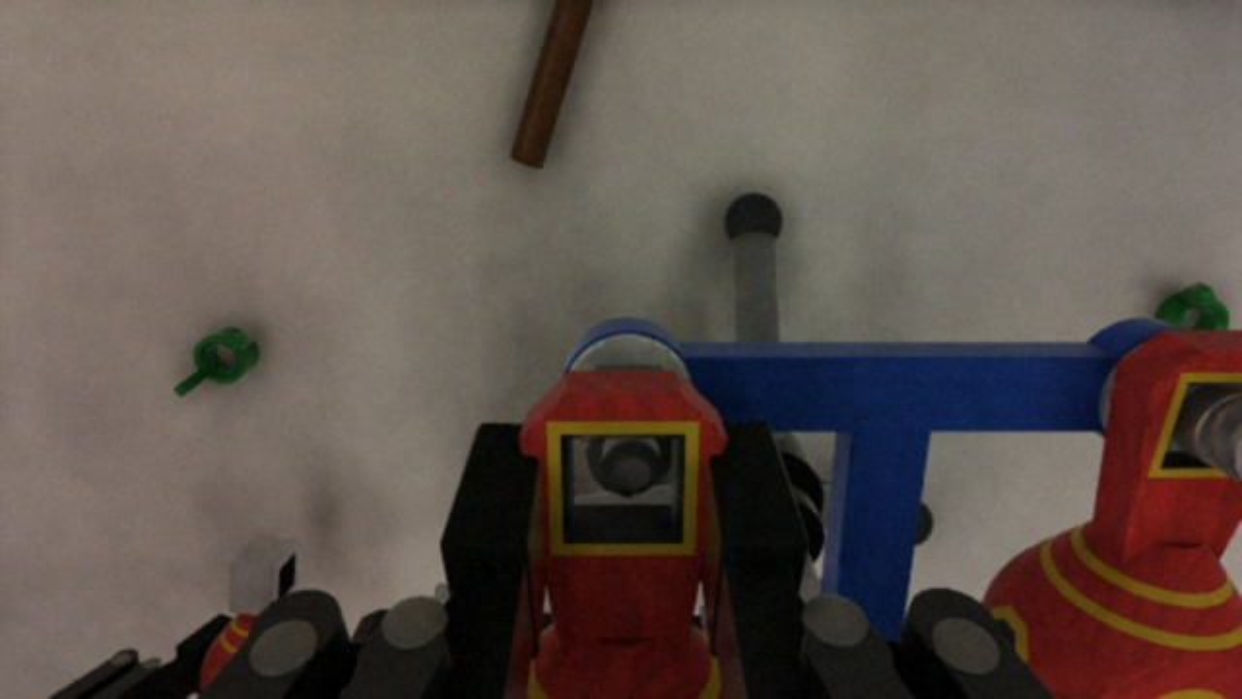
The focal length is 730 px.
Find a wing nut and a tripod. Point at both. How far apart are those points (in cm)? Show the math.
Wing nut: pixel (214, 366), depth: about 25.8 cm
Tripod: pixel (753, 255), depth: about 22.6 cm
Difference across the image: about 18.9 cm
Depth difference = 25.8 - 22.6 = 3.2 cm
Total distance = sqrt(difference across the image^2 + depth difference^2) = sqrt(18.9^2 + 3.2^2) = 19.2 cm
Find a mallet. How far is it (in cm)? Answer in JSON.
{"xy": [559, 66], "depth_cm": 21.9}
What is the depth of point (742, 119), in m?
0.235
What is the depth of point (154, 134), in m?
0.240
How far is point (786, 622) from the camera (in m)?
0.063
